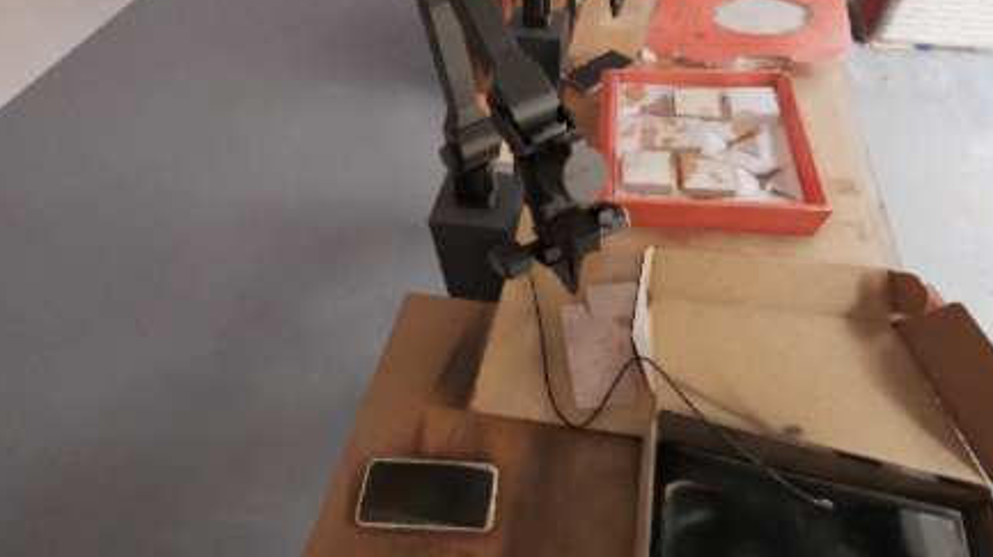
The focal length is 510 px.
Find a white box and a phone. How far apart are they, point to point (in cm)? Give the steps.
White box: at (705, 179), depth ≈ 84.4 cm
Phone: at (407, 482), depth ≈ 62.1 cm
Offset across the image ≈ 60.2 cm
Depth offset = 84.4 − 62.1 = 22.3 cm
Distance = √(offset across the image² + depth offset²) = √(60.2² + 22.3²) = 64.2 cm
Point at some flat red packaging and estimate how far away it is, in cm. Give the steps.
Position in the image: (787, 24)
Opposite edges: (653, 18), (848, 18)
Apparent span = 848 − 653 = 195 px
Actual span ≈ 43.3 cm
Distance from the camera = focal length × actual span / apparent span = 510 × 43.3 / 195 = 113.2 cm
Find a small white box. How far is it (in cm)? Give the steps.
Position in the image: (707, 104)
Opposite edges: (671, 105), (717, 105)
Apparent span = 717 − 671 = 46 px
Actual span ≈ 8.5 cm
Distance from the camera = focal length × actual span / apparent span = 510 × 8.5 / 46 = 94.2 cm
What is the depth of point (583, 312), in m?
0.760
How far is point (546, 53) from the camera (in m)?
1.253
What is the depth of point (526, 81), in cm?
57.3
